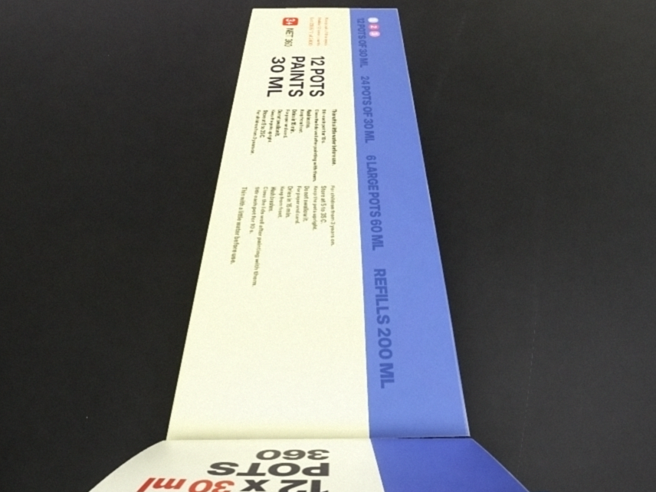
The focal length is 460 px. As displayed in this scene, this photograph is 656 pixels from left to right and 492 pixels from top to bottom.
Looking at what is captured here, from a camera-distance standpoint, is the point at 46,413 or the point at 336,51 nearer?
the point at 46,413

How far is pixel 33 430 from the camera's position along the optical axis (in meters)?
0.150

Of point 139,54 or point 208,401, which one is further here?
point 139,54

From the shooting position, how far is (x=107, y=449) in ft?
0.478

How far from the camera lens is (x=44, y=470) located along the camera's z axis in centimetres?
14.2

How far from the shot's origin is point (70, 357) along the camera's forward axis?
0.165m

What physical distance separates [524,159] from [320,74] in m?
0.109

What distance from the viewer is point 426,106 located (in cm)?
25.1

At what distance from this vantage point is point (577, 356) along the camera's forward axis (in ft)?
0.528

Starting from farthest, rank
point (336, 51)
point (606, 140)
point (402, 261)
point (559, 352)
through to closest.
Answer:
1. point (606, 140)
2. point (336, 51)
3. point (559, 352)
4. point (402, 261)

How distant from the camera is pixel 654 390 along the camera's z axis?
0.153m

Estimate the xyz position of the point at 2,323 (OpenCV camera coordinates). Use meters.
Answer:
(-0.122, 0.029, 0.174)

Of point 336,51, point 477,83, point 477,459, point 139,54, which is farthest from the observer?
point 139,54

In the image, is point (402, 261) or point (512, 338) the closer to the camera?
point (402, 261)

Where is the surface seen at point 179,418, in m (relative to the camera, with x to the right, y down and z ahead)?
(-0.035, 0.041, 0.109)

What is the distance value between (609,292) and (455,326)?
6.5 centimetres

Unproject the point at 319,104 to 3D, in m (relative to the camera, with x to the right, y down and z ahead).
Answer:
(-0.003, -0.055, 0.181)

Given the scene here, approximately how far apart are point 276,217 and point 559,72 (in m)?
0.217

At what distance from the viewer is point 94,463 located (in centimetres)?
14.3

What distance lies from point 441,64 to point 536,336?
17.9 centimetres

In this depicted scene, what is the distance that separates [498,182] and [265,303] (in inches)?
5.48

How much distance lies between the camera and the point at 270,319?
124 millimetres

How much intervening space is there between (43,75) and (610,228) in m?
0.312
